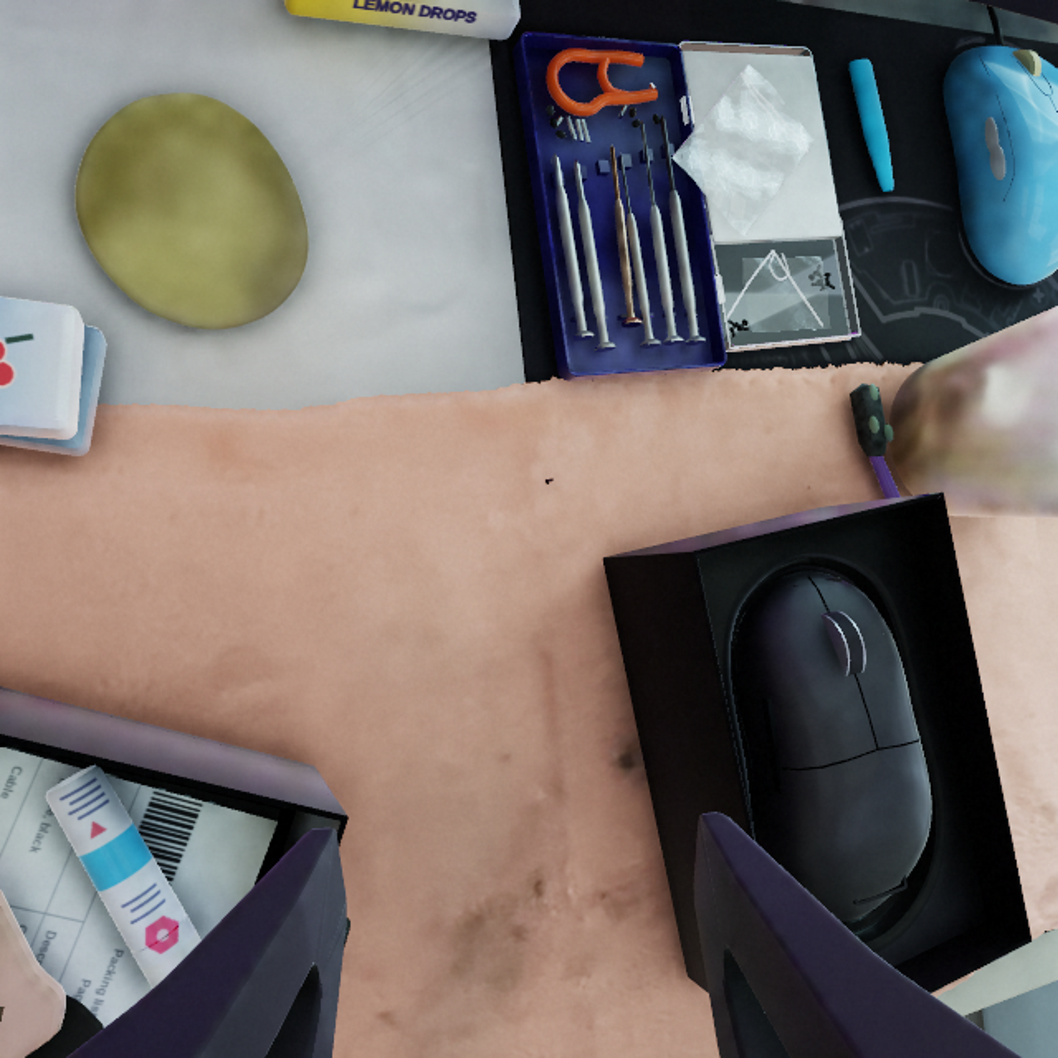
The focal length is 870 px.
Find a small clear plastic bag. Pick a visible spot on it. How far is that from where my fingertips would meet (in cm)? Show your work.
Where the fingertips would meet: pixel (519, 859), depth ~ 10.8 cm
Small clear plastic bag: pixel (726, 149), depth ~ 36.1 cm
Forward = object depth - fingertip depth = 36.1 - 10.8 = 25.3 cm
Right of the fingertips ~ 8.3 cm
Down from the fingertips ~ -19.7 cm
Straight-line distance = sqrt(forward**2 + right**2 + down**2) = sqrt(25.3**2 + 8.3**2 + (-19.7)**2) = 33.1 cm
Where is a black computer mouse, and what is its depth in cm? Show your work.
Position in the image: (805, 729)
Opposite edges: (814, 571), (857, 918)
Size in the image = sqrt((857 - 814)**2 + (918 - 571)**2) = 350 px
Physical size ~ 12.2 cm
Depth = focal length * physical size / size in the image = 870 * 12.2 / 350 = 30.3 cm
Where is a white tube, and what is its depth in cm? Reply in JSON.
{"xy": [88, 830], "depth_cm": 23.8}
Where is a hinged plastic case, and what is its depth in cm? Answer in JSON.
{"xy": [774, 306], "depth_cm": 37.2}
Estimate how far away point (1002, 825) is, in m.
0.322
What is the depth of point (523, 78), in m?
0.336
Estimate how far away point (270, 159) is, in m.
0.301
